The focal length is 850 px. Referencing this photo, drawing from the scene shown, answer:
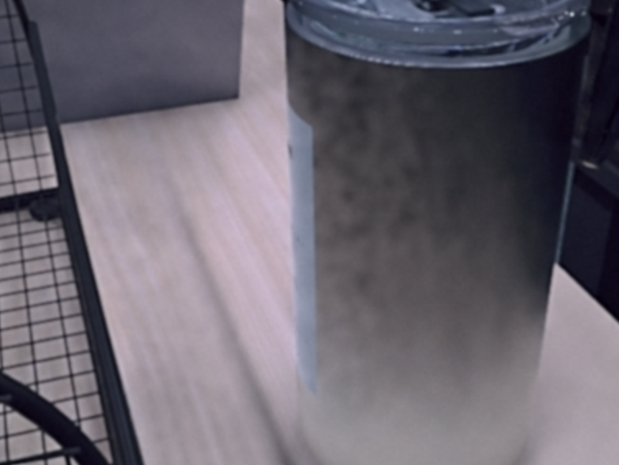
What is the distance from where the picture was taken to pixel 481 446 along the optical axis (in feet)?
0.921

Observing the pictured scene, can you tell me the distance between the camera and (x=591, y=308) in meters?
0.382

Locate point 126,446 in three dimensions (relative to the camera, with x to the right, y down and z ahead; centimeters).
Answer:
(-3.9, 4.5, 18.3)

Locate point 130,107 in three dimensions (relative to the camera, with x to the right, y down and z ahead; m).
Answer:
(-0.117, -0.082, 0.563)

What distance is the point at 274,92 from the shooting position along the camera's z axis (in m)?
0.594

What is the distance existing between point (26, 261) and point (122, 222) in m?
0.060

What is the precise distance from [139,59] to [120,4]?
0.038m

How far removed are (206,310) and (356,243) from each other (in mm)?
161

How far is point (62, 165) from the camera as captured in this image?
288 mm

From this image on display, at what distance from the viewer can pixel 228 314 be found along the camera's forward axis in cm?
38.5

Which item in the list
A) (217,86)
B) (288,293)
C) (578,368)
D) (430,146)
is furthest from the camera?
(217,86)

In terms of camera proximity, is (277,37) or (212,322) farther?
(277,37)

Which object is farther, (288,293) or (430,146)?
(288,293)

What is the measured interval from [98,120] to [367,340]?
35.5 cm

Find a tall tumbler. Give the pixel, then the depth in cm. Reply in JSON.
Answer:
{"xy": [438, 218], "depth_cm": 22.9}

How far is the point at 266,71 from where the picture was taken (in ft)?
2.055

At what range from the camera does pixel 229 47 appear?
559mm

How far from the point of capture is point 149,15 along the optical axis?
1.735 ft
